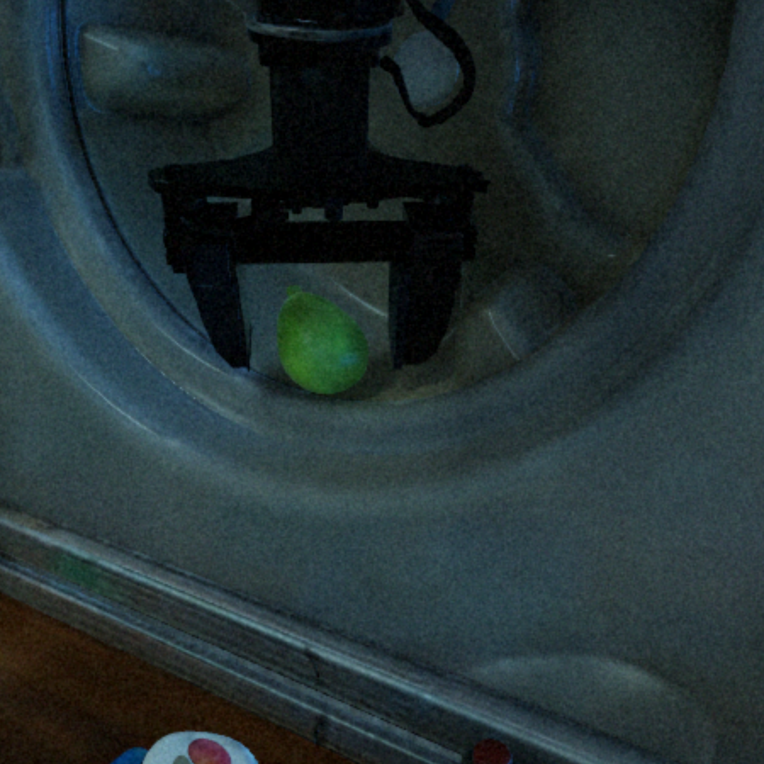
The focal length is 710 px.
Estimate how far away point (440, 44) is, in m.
0.272
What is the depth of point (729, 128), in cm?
16.1
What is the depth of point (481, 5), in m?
0.261
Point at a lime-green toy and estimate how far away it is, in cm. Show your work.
Location: (304, 328)
Endpoints: (277, 326), (366, 365)
Apparent span = sqrt((366 - 277)^2 + (365 - 326)^2) = 97 px
Actual span ≈ 3.4 cm
Depth = focal length * actual span / apparent span = 710 * 3.4 / 97 = 24.9 cm
